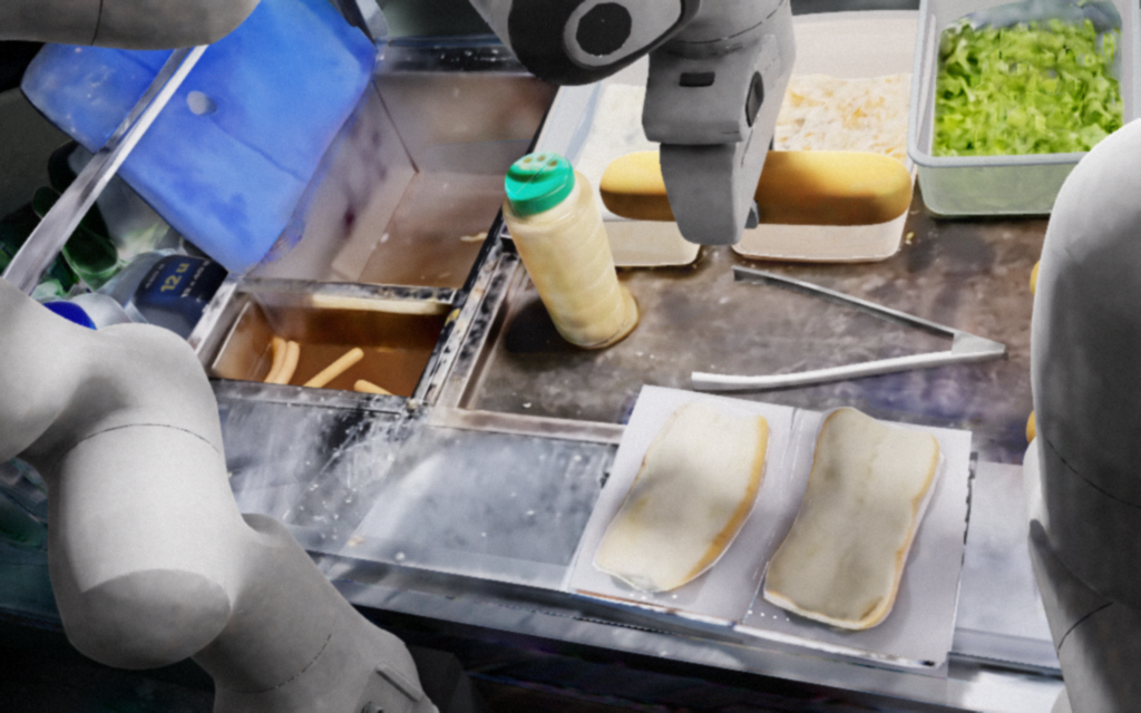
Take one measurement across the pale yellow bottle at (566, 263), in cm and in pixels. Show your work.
True size ≈ 8.1 cm
Edge pixels: (530, 277), (609, 247)
Size in the image = √((609 - 530)² + (277 - 247)²) = 85 px
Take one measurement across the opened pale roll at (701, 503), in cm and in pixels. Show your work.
True size ≈ 10.0 cm
Edge pixels: (645, 469), (740, 527)
Size in the image = √((740 - 645)² + (527 - 469)²) = 111 px
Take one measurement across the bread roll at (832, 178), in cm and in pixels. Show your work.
True size ≈ 5.1 cm
Edge pixels: (832, 150), (832, 226)
Size in the image = 226 - 150 = 76 px
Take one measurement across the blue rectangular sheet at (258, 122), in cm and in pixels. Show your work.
True size ≈ 18.8 cm
Edge pixels: (189, 71), (317, 165)
Size in the image = √((317 - 189)² + (165 - 71)²) = 159 px
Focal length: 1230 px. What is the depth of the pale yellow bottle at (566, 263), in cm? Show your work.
Depth = focal length · true size / size in the image = 1230 · 8.1 / 85 = 117.2 cm
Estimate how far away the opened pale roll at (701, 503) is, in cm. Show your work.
Depth = focal length · true size / size in the image = 1230 · 10.0 / 111 = 110.8 cm
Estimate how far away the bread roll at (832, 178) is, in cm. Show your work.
Depth = focal length · true size / size in the image = 1230 · 5.1 / 76 = 82.5 cm
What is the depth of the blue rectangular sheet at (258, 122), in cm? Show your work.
Depth = focal length · true size / size in the image = 1230 · 18.8 / 159 = 145.4 cm
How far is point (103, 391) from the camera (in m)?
0.756
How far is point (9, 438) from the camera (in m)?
0.678
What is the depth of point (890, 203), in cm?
82.3
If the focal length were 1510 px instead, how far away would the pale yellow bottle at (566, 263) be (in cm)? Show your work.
Depth = focal length · true size / size in the image = 1510 · 8.1 / 85 = 143.9 cm
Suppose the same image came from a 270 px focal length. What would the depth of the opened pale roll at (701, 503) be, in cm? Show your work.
Depth = focal length · true size / size in the image = 270 · 10.0 / 111 = 24.3 cm
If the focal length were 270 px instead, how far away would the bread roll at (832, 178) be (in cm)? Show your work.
Depth = focal length · true size / size in the image = 270 · 5.1 / 76 = 18.1 cm
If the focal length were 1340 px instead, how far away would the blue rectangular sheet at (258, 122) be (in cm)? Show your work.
Depth = focal length · true size / size in the image = 1340 · 18.8 / 159 = 158.4 cm
